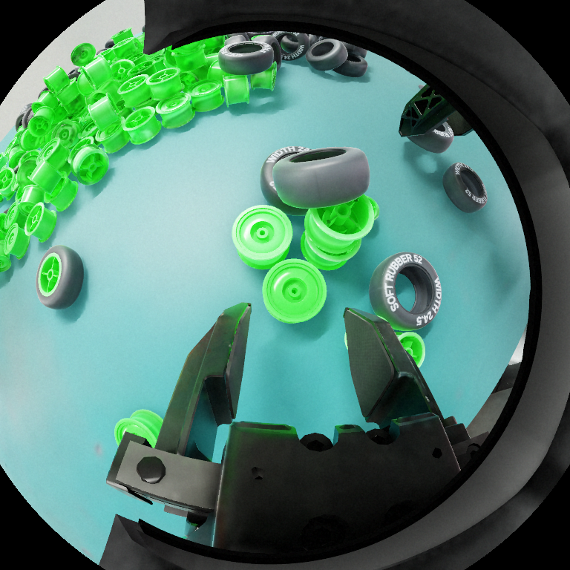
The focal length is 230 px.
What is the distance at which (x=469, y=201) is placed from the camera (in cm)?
14.8

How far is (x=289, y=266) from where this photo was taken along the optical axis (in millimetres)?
124

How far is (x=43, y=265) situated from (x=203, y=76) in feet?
0.744

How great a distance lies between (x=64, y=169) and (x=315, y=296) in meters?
0.274

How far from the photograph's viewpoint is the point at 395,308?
12.1cm

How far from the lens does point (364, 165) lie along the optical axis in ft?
0.303

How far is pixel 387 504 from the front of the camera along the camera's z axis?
17 millimetres

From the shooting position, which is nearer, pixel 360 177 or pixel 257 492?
pixel 257 492

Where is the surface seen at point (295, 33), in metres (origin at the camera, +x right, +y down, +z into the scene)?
(0.012, -0.290, 0.154)

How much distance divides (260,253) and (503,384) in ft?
1.084

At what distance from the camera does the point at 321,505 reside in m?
0.018

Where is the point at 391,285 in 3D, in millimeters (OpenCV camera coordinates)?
(61, 0, 123)

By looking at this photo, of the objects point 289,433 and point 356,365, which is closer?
point 289,433

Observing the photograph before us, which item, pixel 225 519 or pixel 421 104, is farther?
pixel 421 104

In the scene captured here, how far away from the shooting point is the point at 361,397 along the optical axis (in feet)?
0.254

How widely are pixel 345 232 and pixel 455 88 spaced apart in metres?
0.116

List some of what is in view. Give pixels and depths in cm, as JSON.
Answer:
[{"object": "plain dark grey tire", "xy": [329, 170], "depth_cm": 8.7}, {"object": "heaped green hub", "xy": [235, 91], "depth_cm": 14.9}, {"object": "lettered tire", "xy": [420, 281], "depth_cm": 14.5}, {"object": "heaped dark grey tire", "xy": [240, 51], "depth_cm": 14.0}]

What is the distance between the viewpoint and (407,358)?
0.063 metres
